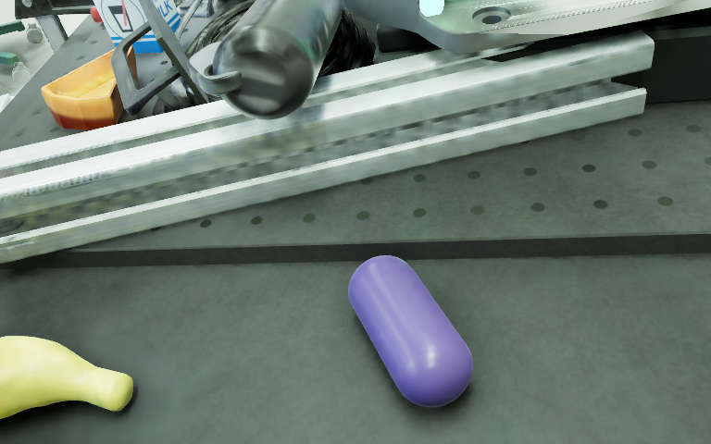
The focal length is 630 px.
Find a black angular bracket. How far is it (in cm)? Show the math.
Position in the image: (126, 80)
Edge pixels: (115, 80), (181, 47)
Size in the image = √((181 - 115)² + (80 - 47)²) = 74 px
Real size ≈ 4.4 cm
Depth = focal length × real size / size in the image = 630 × 4.4 / 74 = 37.5 cm
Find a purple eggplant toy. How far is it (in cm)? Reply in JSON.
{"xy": [418, 349], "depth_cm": 21.2}
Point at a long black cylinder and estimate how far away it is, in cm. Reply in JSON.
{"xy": [260, 47], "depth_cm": 24.5}
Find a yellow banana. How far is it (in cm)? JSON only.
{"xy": [62, 372], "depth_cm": 24.1}
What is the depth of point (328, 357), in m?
0.251
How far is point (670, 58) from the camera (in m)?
0.298
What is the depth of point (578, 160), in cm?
29.6
